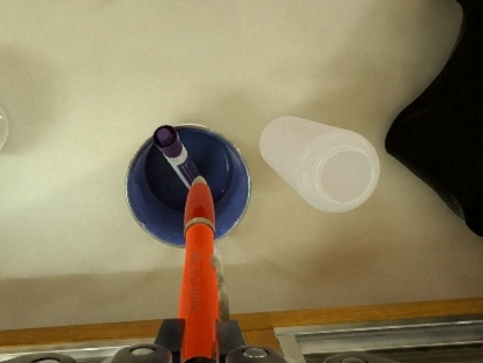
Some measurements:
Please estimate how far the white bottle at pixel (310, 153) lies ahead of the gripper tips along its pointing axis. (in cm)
Roughly 12.3 cm

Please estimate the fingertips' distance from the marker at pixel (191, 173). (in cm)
Roughly 23.9 cm

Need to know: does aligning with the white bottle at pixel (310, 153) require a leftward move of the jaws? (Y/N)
N

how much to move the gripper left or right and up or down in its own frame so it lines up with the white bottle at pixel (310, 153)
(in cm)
Right 6.7 cm / up 8.0 cm

